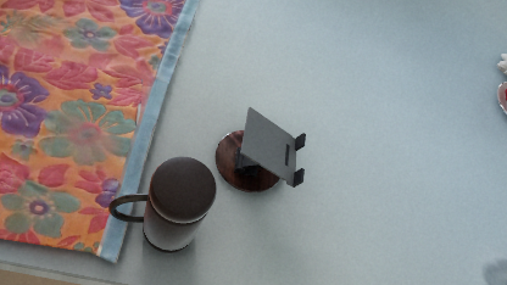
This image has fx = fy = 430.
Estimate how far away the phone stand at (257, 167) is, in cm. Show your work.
Actual span ~ 9.6 cm
Edges: (246, 192), (278, 126)
Span in the image = sqrt((278 - 246)**2 + (192 - 126)**2) = 73 px
Distance from the camera = focal length * actual span / span in the image = 430 * 9.6 / 73 = 56.5 cm
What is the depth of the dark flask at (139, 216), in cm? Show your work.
Actual span ~ 10.1 cm
Edges: (108, 204), (193, 238)
Span in the image = sqrt((193 - 108)**2 + (238 - 204)**2) = 92 px
Distance from the camera = focal length * actual span / span in the image = 430 * 10.1 / 92 = 47.2 cm
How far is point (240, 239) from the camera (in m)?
0.545
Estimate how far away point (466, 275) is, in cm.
60.0
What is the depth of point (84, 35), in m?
0.619
